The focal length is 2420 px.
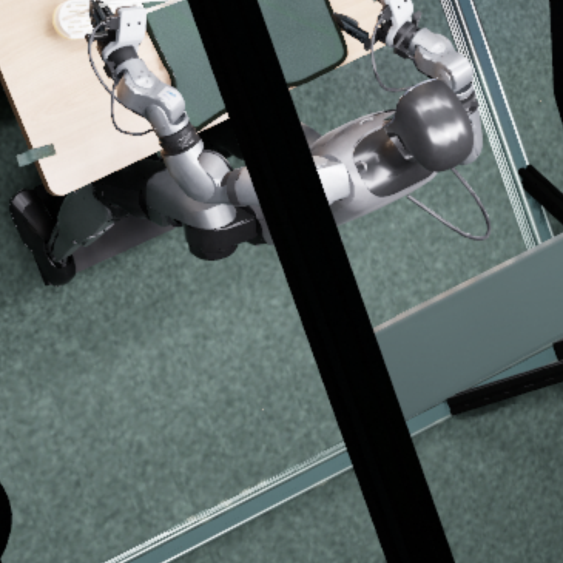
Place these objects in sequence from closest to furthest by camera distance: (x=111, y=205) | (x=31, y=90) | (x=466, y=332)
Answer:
(x=466, y=332)
(x=31, y=90)
(x=111, y=205)

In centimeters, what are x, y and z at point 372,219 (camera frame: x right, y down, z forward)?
(19.6, -13.3, 521.8)

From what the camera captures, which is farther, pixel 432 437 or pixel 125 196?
pixel 432 437

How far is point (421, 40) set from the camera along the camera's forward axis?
13.523ft

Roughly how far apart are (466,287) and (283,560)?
2.31 m

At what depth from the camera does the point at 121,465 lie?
484.7cm

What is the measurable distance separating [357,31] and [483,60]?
1246 mm

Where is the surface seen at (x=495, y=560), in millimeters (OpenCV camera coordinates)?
(472, 614, 5334)

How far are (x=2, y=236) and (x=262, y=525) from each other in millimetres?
826

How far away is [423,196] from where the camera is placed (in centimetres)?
529.5

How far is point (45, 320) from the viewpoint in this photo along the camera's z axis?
4778 mm

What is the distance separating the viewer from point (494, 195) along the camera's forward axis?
5.40m

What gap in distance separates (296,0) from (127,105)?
1.952 feet

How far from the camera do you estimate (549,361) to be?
5.39 meters

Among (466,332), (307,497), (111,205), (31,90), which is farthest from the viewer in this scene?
(307,497)

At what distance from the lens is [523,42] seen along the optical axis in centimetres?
547.8

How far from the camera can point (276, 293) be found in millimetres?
5073

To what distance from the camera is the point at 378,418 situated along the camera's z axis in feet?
7.82

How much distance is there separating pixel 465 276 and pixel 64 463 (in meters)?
1.07

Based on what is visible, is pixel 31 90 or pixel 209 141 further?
pixel 209 141

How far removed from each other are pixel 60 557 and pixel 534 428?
3.976 ft

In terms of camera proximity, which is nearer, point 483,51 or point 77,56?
point 77,56

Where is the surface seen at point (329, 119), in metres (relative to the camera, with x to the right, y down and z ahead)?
(0.102, -0.347, 5.175)
